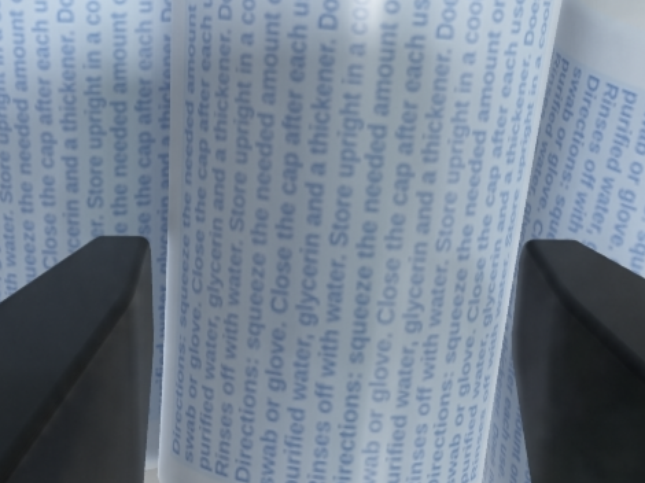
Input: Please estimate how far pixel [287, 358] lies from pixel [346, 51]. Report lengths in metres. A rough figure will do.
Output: 0.03 m.
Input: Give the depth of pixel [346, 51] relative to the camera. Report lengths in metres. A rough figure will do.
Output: 0.14 m.
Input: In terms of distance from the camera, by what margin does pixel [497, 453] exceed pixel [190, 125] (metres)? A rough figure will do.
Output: 0.03 m.
